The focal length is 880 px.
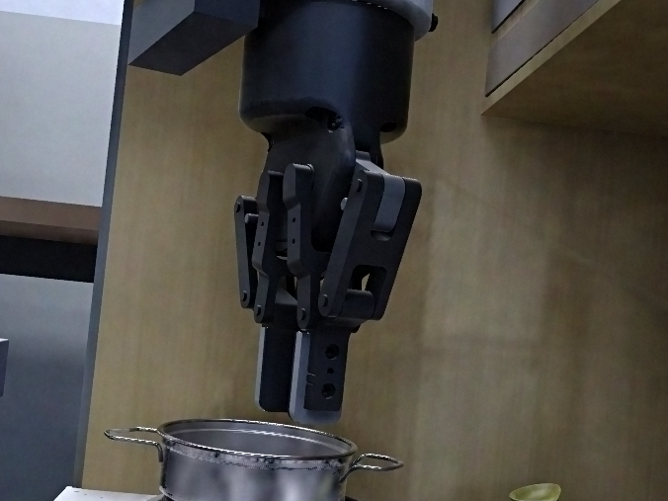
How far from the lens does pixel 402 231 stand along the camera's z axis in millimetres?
337

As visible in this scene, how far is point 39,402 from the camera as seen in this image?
73.26 inches

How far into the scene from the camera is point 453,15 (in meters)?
0.52

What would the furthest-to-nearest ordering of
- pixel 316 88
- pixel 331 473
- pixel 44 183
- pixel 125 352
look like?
1. pixel 44 183
2. pixel 125 352
3. pixel 331 473
4. pixel 316 88

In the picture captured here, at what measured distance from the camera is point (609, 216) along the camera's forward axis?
52.4 centimetres

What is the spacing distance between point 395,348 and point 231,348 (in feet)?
0.31

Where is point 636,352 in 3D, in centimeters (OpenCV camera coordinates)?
(17.8, 6.0, 52.1)

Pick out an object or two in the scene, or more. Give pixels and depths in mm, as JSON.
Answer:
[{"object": "silver pot", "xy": [271, 464], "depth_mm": 373}]

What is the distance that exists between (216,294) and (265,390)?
120mm

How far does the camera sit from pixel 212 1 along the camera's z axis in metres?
0.32

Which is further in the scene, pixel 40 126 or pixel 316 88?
pixel 40 126

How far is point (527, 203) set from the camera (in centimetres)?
51.9

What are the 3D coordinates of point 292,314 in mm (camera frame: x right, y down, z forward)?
(-19, 29, 399)

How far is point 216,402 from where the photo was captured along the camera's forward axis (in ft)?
1.62

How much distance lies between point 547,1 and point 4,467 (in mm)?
1741

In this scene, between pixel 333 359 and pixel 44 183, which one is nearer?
pixel 333 359

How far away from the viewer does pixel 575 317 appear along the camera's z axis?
519mm

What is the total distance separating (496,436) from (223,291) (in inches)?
7.06
